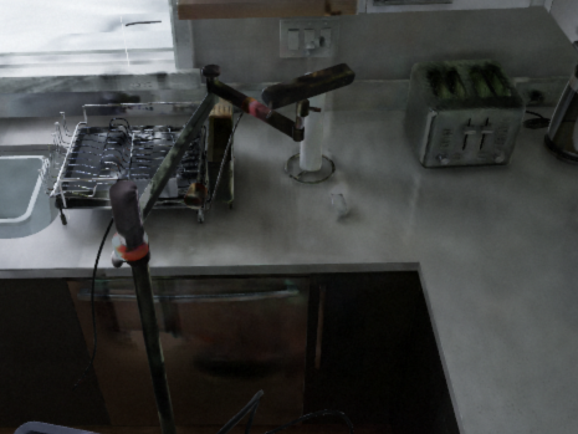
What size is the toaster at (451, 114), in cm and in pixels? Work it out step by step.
True size ≈ 34.3 cm
Endpoints: (405, 116), (525, 111)
Apparent size = √((525 − 405)² + (116 − 111)²) = 120 px
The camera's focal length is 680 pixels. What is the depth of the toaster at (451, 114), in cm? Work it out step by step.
Depth = focal length × true size / apparent size = 680 × 34.3 / 120 = 194.4 cm
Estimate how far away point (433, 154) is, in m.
1.852
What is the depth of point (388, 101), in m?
2.100
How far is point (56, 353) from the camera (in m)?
1.939
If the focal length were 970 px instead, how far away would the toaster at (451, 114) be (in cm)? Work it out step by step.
Depth = focal length × true size / apparent size = 970 × 34.3 / 120 = 277.3 cm
